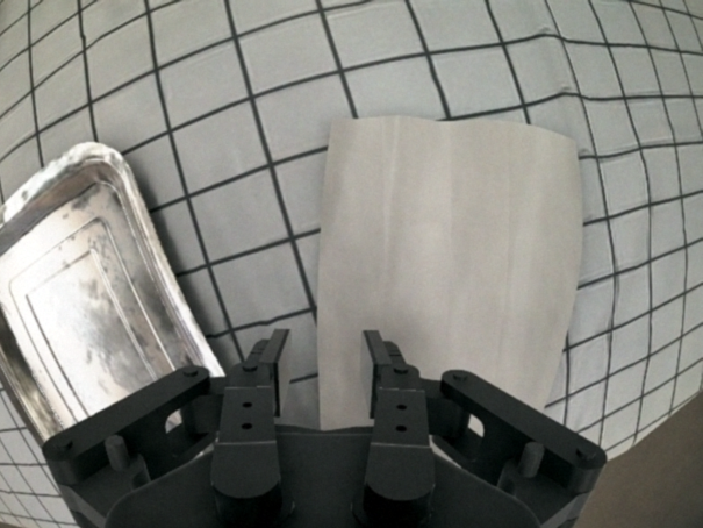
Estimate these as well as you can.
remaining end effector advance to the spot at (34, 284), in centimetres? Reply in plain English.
The approach depth from the fingertips to the spot at (34, 284) is about 4 cm.
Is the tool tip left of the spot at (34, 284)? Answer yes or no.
no
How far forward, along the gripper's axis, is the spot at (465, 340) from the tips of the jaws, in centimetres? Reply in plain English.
Counting only the direction the gripper points, the spot at (465, 340) is ahead of the jaw tips by 4 cm.
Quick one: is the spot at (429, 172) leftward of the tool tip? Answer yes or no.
no
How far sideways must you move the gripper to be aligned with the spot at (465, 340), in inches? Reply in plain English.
The side-to-side move that centers the gripper on the spot at (465, 340) is 3 in to the right.
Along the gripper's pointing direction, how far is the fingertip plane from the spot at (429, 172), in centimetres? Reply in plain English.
Measured along the approach axis, the fingertips are short of the spot at (429, 172) by 4 cm.
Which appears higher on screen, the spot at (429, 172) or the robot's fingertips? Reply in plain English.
The spot at (429, 172) is higher in the picture.
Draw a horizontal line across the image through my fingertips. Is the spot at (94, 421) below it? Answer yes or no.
Yes.
